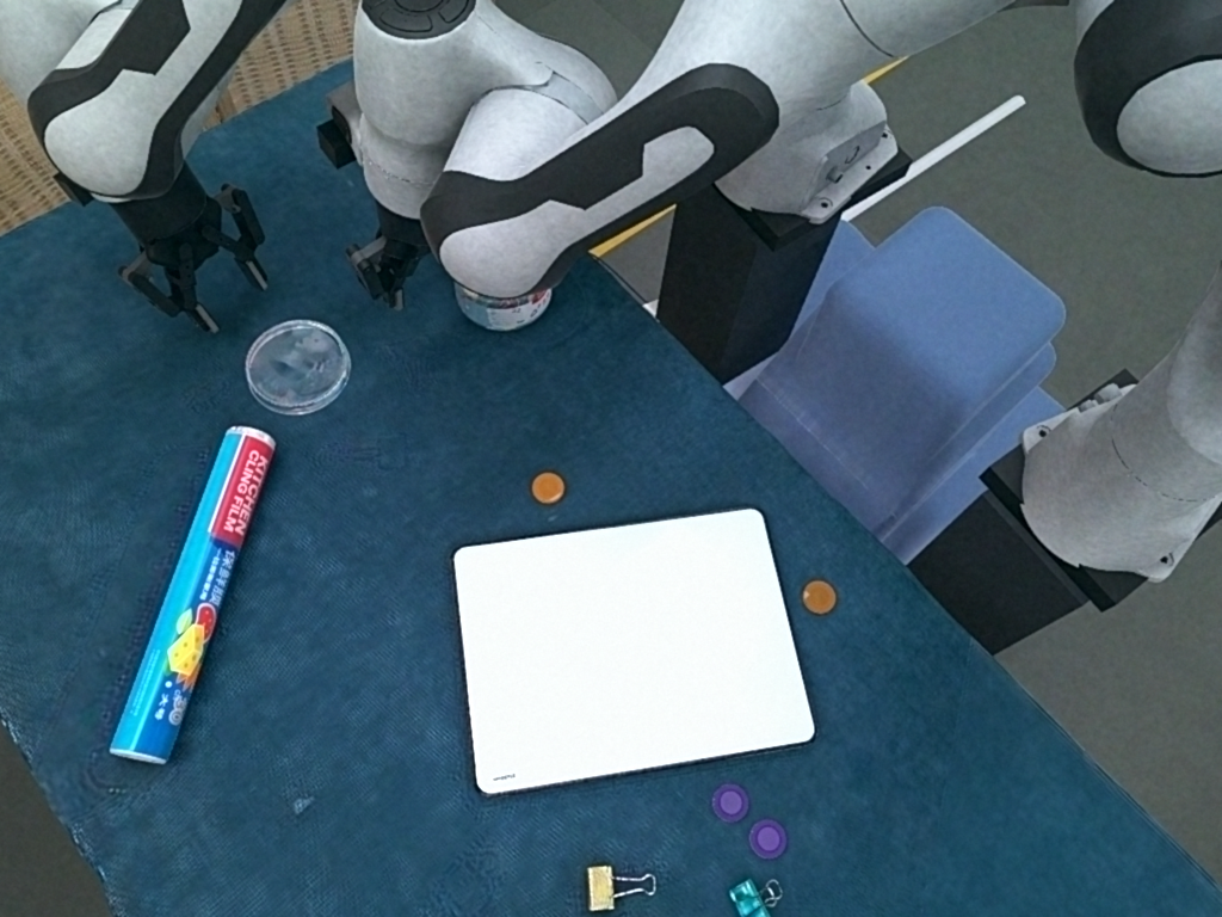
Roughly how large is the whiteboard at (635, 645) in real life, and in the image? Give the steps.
Real size ~ 30.5 cm
Opposite edges: (462, 673), (792, 621)
Size in the image = sqrt((792 - 462)**2 + (673 - 621)**2) = 334 px
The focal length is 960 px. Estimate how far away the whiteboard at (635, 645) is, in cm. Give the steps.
Depth = focal length * real size / size in the image = 960 * 30.5 / 334 = 87.7 cm
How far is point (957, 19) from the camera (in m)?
0.453
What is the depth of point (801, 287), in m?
1.266
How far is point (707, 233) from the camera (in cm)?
115.9
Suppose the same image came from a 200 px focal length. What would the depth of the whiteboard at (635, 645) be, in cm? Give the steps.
Depth = focal length * real size / size in the image = 200 * 30.5 / 334 = 18.3 cm
